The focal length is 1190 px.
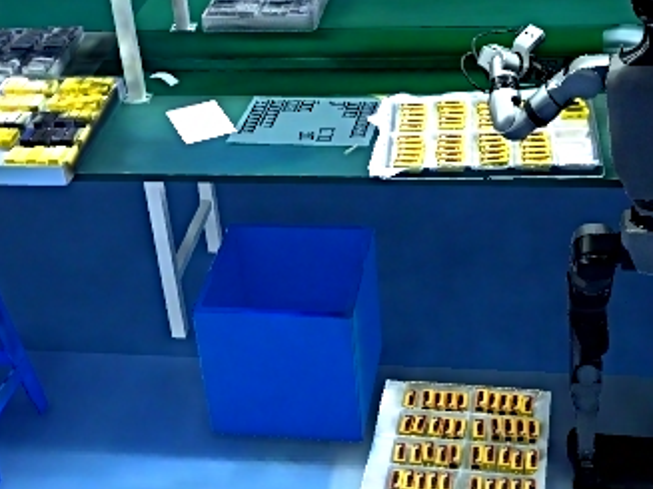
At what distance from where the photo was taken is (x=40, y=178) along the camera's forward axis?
2.747m

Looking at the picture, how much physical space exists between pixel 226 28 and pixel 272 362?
103.0 cm

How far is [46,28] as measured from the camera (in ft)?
11.411

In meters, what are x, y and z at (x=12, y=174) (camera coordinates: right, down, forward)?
(-0.730, -0.162, 2.753)

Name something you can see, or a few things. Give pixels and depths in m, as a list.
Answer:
- white tray [584, 162]: 2.640 m
- blue crate [318, 338]: 2.904 m

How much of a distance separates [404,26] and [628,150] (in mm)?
1135

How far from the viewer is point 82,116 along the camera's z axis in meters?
2.916

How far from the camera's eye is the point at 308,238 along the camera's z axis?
10.543ft

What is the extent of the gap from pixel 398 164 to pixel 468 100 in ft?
1.128

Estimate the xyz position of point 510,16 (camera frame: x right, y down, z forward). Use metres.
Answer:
(0.516, -0.640, 3.348)

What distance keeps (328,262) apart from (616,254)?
0.941m

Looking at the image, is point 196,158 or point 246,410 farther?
point 246,410

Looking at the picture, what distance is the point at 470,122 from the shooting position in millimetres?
2804

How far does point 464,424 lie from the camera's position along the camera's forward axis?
2.751 m

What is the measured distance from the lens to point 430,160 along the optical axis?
2.693 meters

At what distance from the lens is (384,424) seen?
277.0 centimetres

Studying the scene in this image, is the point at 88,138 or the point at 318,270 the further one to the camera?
the point at 318,270

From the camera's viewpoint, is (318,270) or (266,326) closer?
(266,326)
